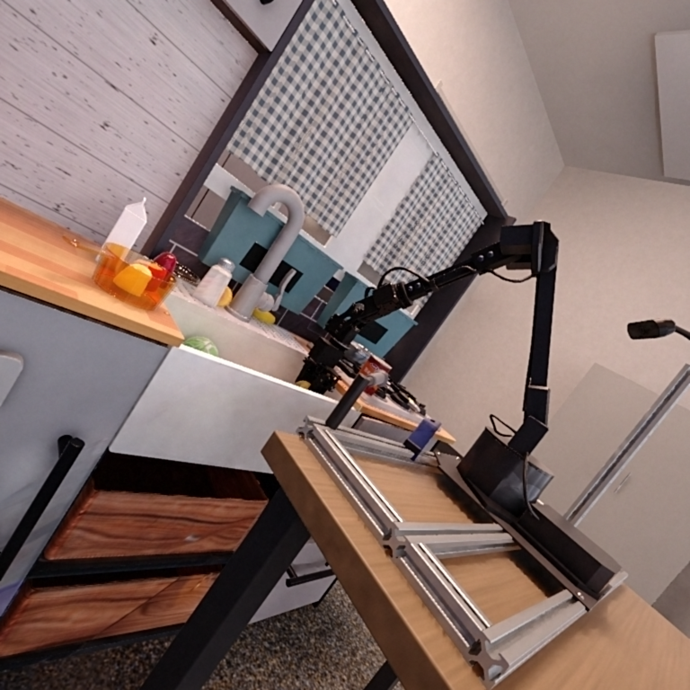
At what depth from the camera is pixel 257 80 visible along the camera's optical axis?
1.720ft

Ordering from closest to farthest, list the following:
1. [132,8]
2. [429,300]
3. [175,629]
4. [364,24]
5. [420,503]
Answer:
[420,503]
[132,8]
[364,24]
[175,629]
[429,300]

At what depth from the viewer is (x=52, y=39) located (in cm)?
43.6

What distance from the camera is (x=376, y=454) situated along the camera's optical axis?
44.7cm

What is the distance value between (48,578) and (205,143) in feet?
2.367

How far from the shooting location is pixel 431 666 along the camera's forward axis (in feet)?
0.703

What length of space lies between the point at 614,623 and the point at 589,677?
201mm

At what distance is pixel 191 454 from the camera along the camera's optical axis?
50.7 centimetres

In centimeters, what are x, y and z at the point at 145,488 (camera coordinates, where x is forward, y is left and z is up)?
(69.7, 35.1, -25.2)

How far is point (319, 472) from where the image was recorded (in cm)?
33.5

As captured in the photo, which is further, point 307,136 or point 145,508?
point 307,136

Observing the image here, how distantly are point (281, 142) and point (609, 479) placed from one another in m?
0.747

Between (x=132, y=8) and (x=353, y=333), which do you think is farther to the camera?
(x=353, y=333)

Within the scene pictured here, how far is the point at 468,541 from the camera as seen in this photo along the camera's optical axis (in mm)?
347

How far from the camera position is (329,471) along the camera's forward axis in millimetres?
339

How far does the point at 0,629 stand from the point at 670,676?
785mm

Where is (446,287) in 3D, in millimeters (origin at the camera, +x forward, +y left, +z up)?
(1027, -265, 151)
